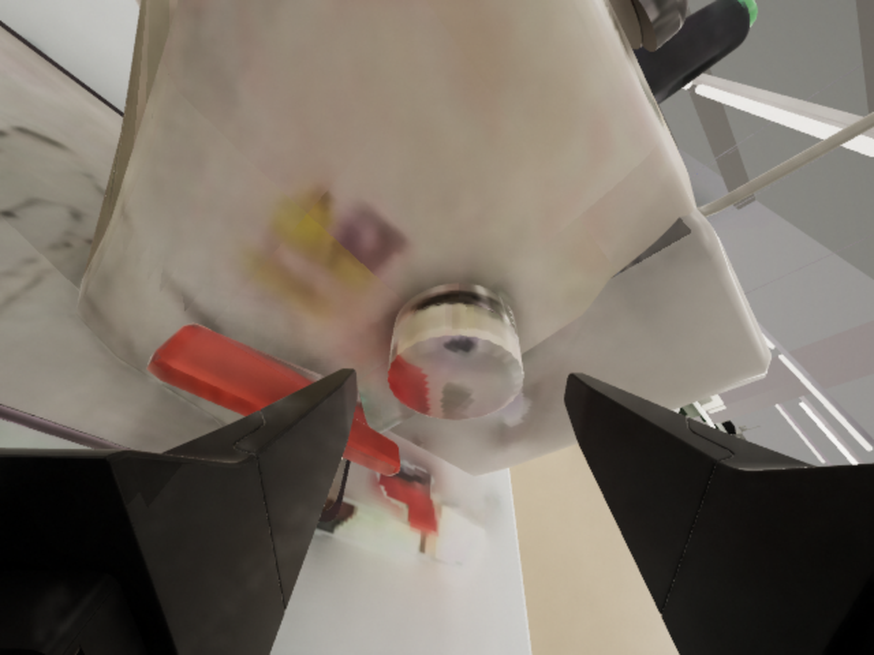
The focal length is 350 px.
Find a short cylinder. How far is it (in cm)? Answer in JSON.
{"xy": [477, 362], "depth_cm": 10.8}
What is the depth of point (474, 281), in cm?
12.1
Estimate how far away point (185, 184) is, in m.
0.108
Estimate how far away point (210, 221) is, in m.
0.113
